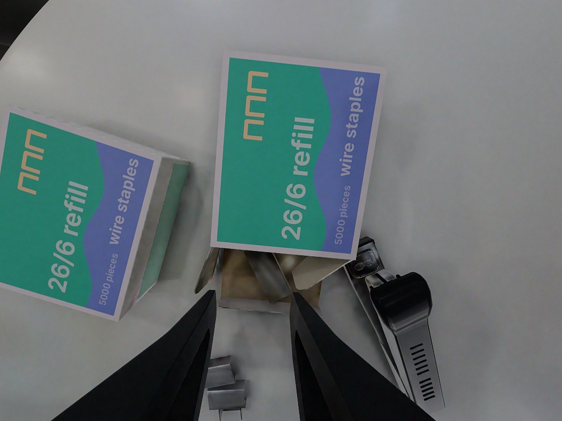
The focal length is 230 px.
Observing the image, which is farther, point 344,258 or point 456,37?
point 456,37

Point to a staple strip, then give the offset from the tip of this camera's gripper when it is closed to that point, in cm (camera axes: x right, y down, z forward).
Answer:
[273,283], offset (0.8, -0.5, 1.2)

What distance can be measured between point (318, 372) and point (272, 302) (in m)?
0.055

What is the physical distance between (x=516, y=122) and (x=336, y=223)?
0.108m

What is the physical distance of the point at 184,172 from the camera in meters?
0.102

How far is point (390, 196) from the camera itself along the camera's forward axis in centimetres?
12.0

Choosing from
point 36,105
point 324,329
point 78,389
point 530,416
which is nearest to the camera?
point 324,329

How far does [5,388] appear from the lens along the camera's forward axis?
0.118 m

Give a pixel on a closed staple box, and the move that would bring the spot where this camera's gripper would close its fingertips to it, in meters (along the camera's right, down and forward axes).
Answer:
(98, 208), offset (-0.052, -0.041, -0.026)

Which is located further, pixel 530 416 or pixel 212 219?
pixel 530 416

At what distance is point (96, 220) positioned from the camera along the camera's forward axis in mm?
76

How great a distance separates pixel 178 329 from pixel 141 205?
0.141 feet

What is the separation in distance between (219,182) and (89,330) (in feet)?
0.388

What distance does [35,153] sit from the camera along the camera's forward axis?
71 millimetres

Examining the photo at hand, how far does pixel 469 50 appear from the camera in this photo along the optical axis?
113 mm

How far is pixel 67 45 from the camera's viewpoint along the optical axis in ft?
0.314

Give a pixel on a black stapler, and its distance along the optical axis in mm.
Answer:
(400, 325), 88 mm

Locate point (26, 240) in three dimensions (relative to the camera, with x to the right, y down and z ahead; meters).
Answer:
(-0.092, 0.011, 0.075)

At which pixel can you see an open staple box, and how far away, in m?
(322, 167), 0.081 m

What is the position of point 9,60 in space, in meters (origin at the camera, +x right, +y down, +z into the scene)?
(-0.123, -0.068, 0.094)

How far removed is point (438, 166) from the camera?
0.120m
